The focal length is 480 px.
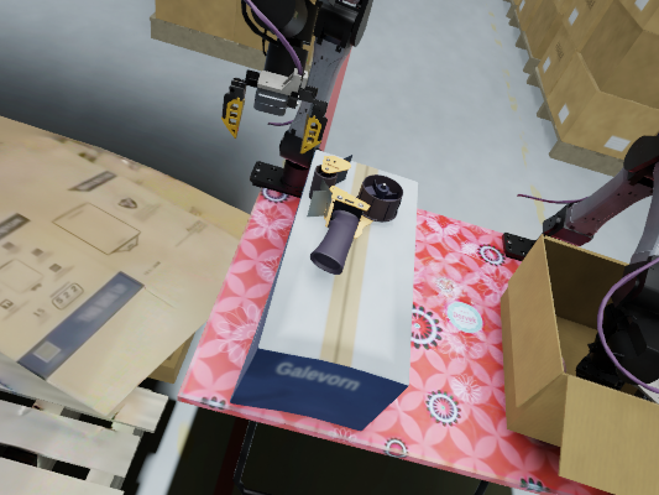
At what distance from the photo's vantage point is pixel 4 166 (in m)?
1.64

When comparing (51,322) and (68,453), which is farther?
(51,322)

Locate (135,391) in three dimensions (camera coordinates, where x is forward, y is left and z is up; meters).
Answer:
(1.320, 0.536, -0.397)

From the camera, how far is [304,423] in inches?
29.80

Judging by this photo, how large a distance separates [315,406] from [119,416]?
78.7 cm

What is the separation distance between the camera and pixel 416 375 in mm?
867

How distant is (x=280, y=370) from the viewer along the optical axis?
65.2 cm

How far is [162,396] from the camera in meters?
1.33

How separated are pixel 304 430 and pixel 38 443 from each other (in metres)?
0.82

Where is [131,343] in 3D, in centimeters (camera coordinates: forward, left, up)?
(131.3, 54.3, -26.3)

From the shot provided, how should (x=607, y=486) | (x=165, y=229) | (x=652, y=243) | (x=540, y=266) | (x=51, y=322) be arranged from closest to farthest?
1. (x=607, y=486)
2. (x=652, y=243)
3. (x=540, y=266)
4. (x=51, y=322)
5. (x=165, y=229)

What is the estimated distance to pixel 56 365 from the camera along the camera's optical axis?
47.93 inches

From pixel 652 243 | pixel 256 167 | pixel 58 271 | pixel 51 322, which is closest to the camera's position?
pixel 652 243

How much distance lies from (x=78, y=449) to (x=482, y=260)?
3.569 feet

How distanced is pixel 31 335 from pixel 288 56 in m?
1.05

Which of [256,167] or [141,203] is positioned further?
[141,203]

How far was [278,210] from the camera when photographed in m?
1.07

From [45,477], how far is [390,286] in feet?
3.24

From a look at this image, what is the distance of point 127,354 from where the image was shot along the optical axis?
4.234ft

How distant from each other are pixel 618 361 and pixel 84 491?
1.16m

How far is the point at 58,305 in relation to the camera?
132.2cm

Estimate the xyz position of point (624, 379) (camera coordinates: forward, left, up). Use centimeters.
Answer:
(70.7, -43.0, -19.1)

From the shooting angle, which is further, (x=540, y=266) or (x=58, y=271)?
(x=58, y=271)
